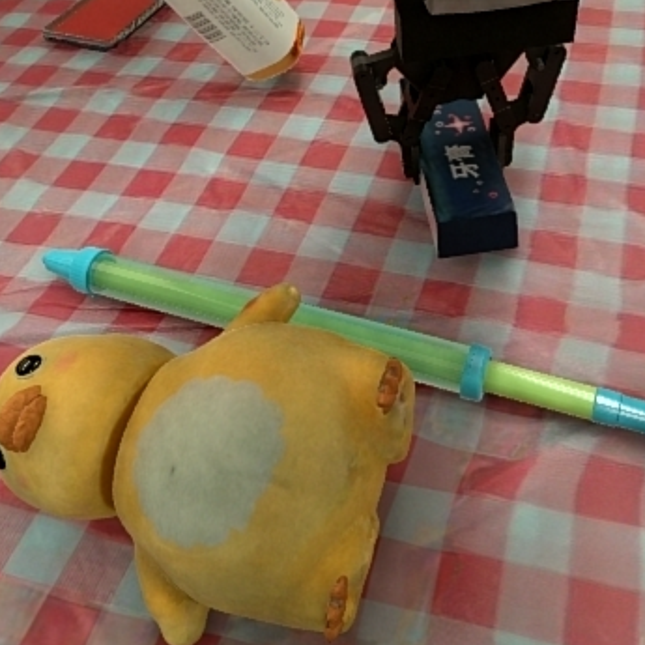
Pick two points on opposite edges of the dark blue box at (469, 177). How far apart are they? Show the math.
True size: about 5.6 cm
Endpoints: (420, 190), (502, 170)
Size in the image = sqrt((502 - 420)^2 + (190 - 170)^2) = 84 px
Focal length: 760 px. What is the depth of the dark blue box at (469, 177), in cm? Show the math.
Depth = focal length * true size / size in the image = 760 * 5.6 / 84 = 50.7 cm
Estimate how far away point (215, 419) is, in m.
0.308
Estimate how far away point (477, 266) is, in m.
0.499
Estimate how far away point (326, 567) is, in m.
0.306
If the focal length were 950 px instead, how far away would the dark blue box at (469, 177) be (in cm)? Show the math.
Depth = focal length * true size / size in the image = 950 * 5.6 / 84 = 63.3 cm
